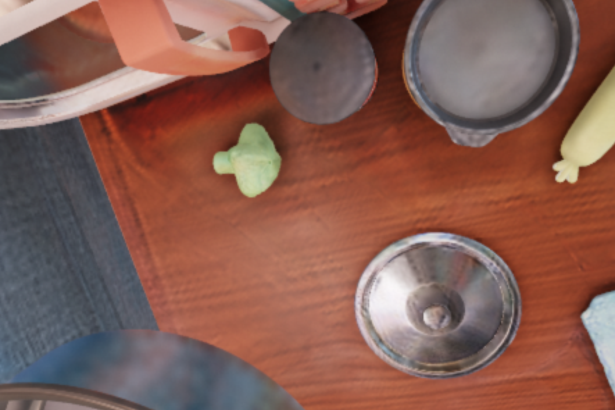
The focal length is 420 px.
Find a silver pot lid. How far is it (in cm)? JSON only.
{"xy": [435, 328], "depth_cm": 25.3}
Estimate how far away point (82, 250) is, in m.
0.34
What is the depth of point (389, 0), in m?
0.22
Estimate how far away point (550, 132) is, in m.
0.23
